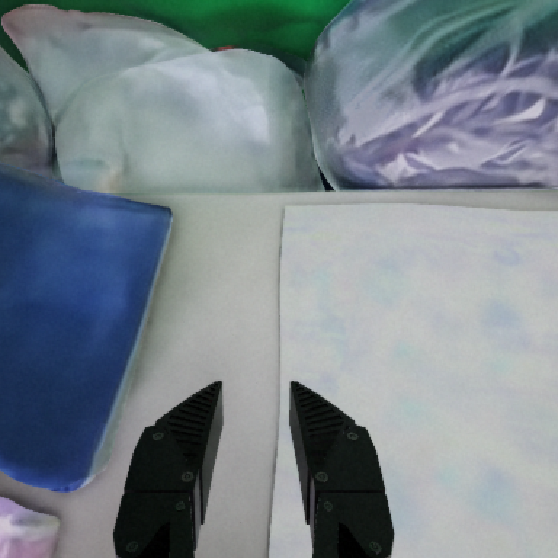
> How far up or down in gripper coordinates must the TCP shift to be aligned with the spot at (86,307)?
Shift 4.2 centimetres up.
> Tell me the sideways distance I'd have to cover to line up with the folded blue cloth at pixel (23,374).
It's 16.1 centimetres left.
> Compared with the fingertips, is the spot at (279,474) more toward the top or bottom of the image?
The spot at (279,474) is nearer the bottom of the image than the fingertips.
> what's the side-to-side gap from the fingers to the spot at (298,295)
For the spot at (298,295): 3.4 centimetres right.
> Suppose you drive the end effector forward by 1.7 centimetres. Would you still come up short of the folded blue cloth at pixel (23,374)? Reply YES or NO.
YES.
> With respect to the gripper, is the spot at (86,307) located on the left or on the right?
That's left.
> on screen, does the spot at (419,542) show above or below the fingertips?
In the image, the spot at (419,542) is below the fingertips.
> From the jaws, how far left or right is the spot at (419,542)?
Around 11.5 centimetres right.
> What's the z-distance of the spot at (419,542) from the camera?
Estimated at 21.9 centimetres.
